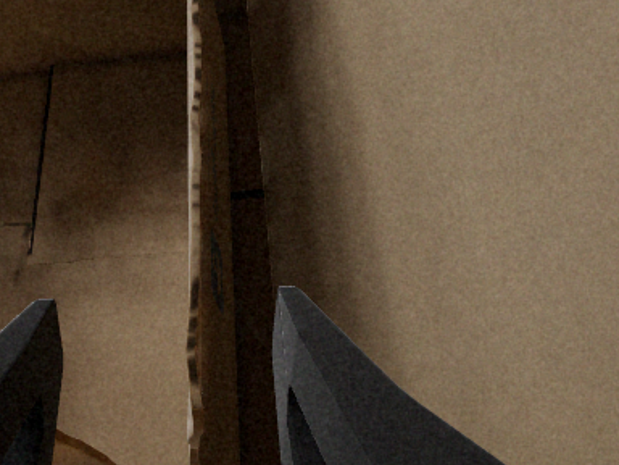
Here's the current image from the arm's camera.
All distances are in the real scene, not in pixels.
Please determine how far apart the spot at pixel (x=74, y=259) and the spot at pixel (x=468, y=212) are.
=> 40.8 centimetres
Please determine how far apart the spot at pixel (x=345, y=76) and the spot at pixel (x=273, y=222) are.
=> 7.1 centimetres
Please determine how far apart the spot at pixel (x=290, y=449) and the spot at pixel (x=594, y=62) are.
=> 18.8 centimetres
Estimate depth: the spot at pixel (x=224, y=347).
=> 45.3 centimetres
